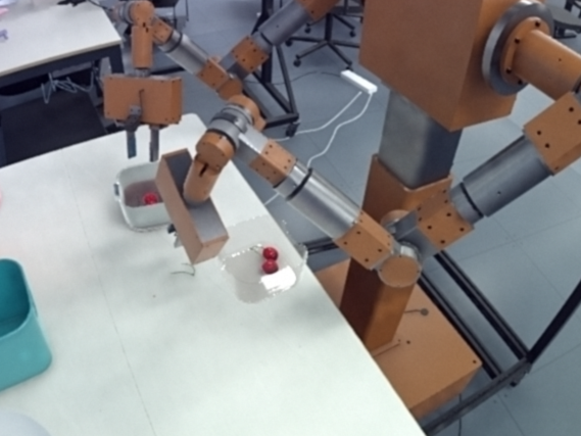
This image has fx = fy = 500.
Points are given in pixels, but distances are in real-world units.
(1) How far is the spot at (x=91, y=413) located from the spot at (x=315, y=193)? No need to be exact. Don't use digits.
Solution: Fifty-one centimetres.
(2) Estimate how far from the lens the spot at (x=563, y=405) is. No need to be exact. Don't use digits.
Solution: One hundred fifty-nine centimetres.
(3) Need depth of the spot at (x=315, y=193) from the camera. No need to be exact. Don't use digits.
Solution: Sixty-three centimetres.
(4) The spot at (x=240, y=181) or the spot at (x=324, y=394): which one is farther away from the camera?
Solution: The spot at (x=240, y=181).
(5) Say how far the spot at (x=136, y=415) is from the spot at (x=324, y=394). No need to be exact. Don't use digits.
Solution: Thirty-one centimetres.
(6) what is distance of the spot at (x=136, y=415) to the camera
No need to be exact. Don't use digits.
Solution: Seventy-three centimetres.
